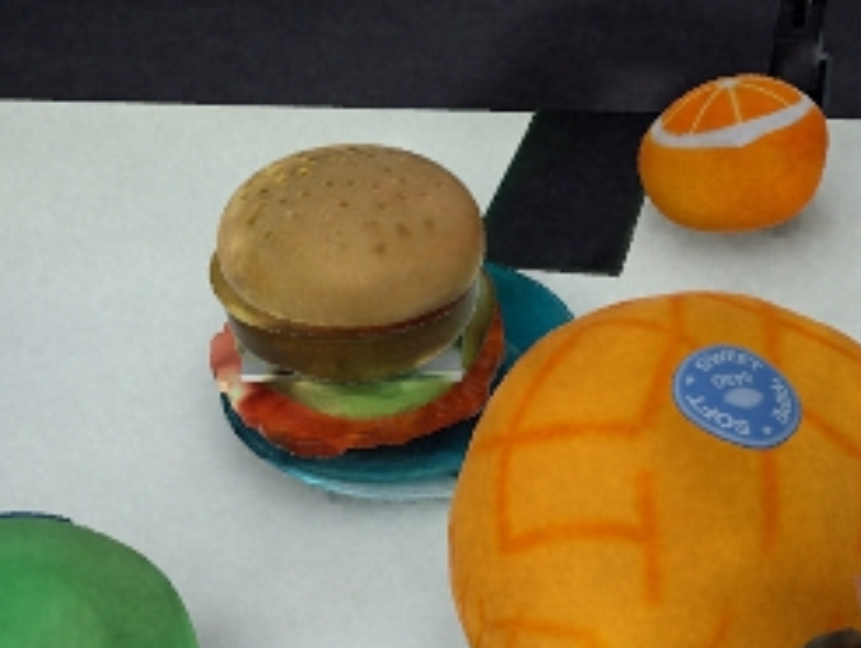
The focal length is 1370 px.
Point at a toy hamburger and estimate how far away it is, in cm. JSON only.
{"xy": [411, 331], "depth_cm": 32.6}
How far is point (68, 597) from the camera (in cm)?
23.9
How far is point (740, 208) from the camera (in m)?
0.403
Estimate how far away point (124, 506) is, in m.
0.344
